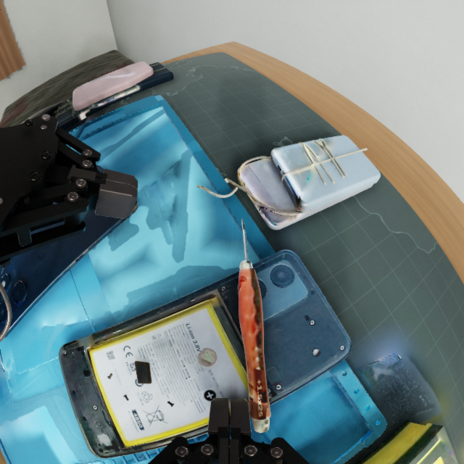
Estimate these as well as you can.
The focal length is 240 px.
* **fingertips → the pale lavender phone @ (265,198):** 13.1 centimeters.
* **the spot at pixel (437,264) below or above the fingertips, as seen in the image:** Above.
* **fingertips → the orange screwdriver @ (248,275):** 6.6 centimeters.
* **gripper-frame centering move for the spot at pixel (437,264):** Right by 18.1 centimeters and up by 3.8 centimeters.
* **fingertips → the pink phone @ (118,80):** 36.6 centimeters.
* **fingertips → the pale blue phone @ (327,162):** 17.8 centimeters.
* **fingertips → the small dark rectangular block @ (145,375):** 4.6 centimeters.
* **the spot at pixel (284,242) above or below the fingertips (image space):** Above.
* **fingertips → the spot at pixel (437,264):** 19.6 centimeters.
